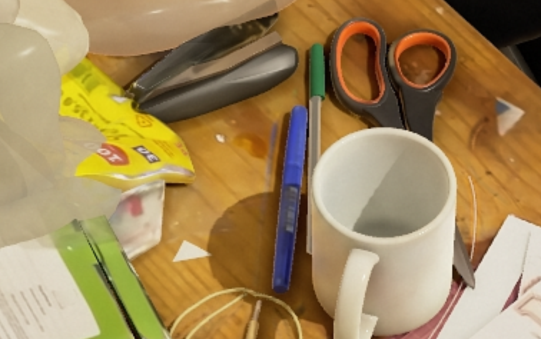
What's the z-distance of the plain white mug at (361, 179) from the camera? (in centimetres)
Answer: 157 cm
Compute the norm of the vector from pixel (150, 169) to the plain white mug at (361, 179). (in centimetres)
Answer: 13 cm
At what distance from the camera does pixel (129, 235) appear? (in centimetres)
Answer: 160 cm
